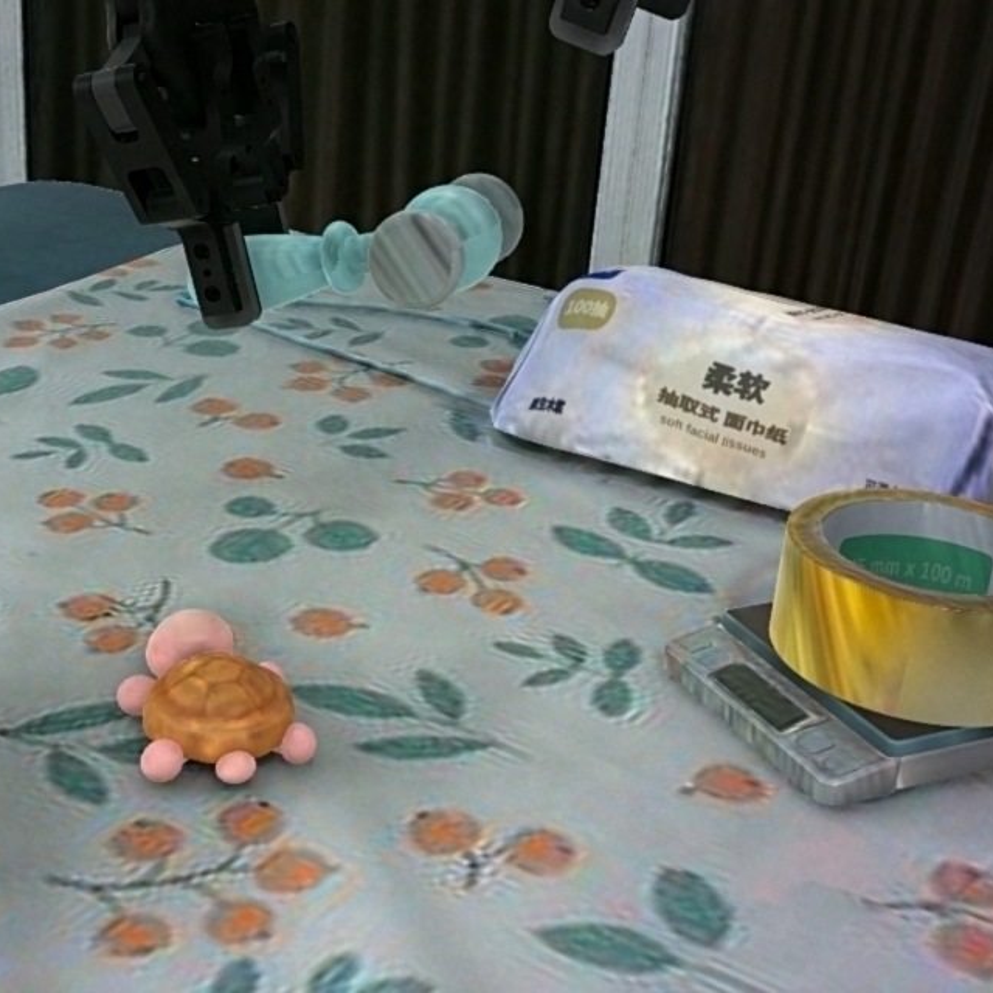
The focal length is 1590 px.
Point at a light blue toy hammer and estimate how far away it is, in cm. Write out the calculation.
Location: (472, 228)
Edges: (257, 294), (522, 221)
Size in pixels = √((522 - 257)² + (294 - 221)²) = 275 px
Real size ≈ 10.1 cm
Depth = focal length × real size / size in pixels = 1590 × 10.1 / 275 = 58.4 cm
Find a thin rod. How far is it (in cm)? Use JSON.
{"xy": [439, 387], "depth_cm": 84.9}
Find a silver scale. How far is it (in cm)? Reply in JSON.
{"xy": [781, 711], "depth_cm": 53.9}
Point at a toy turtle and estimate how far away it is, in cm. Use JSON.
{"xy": [200, 703], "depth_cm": 50.8}
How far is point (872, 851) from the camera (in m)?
0.489
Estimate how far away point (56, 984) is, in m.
0.417
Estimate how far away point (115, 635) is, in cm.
59.2
